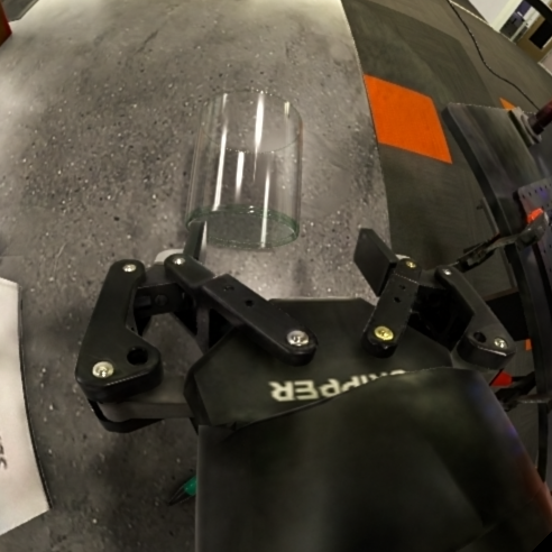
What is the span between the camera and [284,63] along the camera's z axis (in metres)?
0.284

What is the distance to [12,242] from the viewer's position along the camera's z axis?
0.185m

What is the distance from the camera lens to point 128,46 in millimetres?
247

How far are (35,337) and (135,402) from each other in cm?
19.1

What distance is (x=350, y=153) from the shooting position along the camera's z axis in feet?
0.896

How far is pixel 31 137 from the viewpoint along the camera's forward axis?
0.667ft

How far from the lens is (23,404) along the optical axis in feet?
0.529

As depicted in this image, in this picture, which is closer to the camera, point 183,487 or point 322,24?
point 183,487

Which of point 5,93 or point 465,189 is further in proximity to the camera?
point 465,189

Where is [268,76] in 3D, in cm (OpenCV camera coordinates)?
(-0.3, -21.6, 27.4)

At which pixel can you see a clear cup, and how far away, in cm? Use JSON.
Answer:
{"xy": [261, 134], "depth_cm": 16.5}

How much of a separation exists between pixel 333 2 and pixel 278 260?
471mm

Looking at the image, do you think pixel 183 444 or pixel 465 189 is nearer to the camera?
pixel 183 444

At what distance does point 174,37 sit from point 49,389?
39.8cm

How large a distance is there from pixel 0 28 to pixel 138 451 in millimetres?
573

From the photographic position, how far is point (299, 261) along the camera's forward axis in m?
0.239

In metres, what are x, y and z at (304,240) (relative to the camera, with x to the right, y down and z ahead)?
(0.024, -0.029, 0.243)

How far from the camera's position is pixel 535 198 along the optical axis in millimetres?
298
